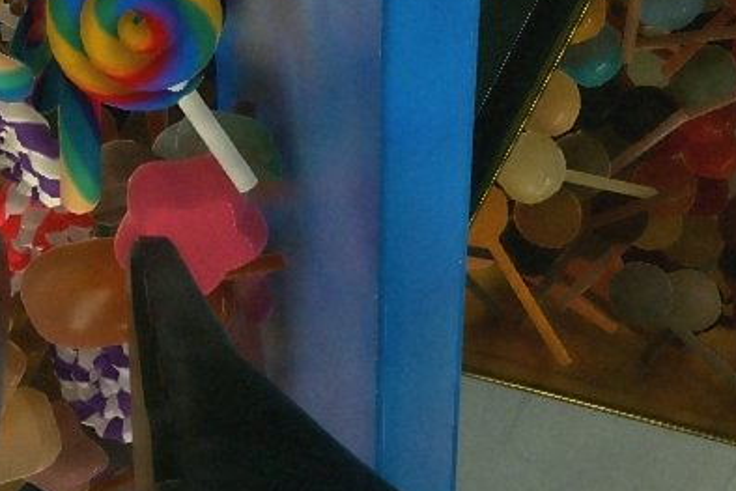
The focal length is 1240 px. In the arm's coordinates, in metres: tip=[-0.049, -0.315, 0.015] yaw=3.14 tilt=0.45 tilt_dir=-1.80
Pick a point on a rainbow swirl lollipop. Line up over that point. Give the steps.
Rainbow swirl lollipop: at (73, 129)
Going straight down, the gripper lands at: (37, 11)
Offset right in the image ≈ 0.004 m
Offset up in the image ≈ -0.007 m
Image right, in the arm's axes = (cos(yaw), sin(yaw)) = (cos(3.14), sin(3.14)) = (-1.000, 0.002)
Image up, in the arm's axes = (-sin(yaw), cos(yaw)) = (-0.002, -1.000)
Move = offset right × image right + offset up × image up = 0.004 × (-1.000, 0.002) + (-0.007) × (-0.002, -1.000) = (-0.004, 0.007) m
Target = tip + move = (-0.049, -0.315) + (-0.004, 0.007) = (-0.053, -0.308) m
Distance to move = √((-0.004)² + 0.007²) = 0.008 m
Lined up to begin with (within 0.02 m)? 0.008 < 0.02, so yes
